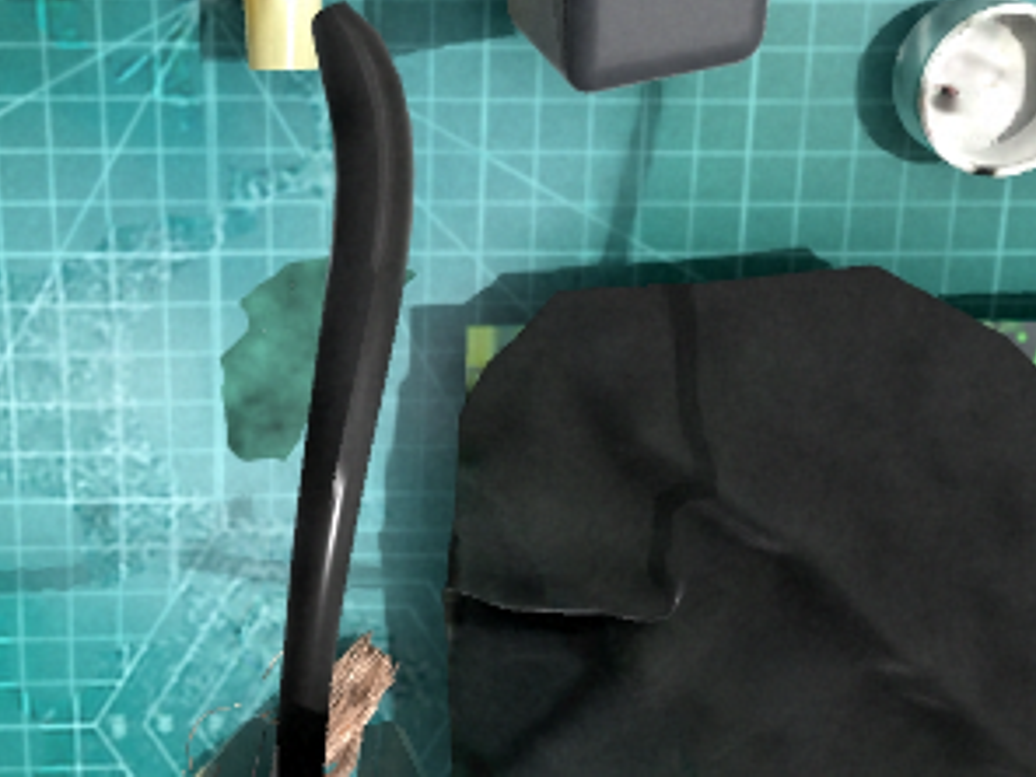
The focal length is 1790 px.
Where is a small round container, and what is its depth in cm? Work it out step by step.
Position in the image: (974, 64)
Edges: (951, 164), (1031, 3)
Span in the image = √((1031 − 951)² + (164 − 3)²) = 180 px
Real span ≈ 3.0 cm
Distance = focal length × real span ÷ span in the image = 1790 × 3.0 ÷ 180 = 29.8 cm
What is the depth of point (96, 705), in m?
0.364
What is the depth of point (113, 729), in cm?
36.6
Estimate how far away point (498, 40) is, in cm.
32.4
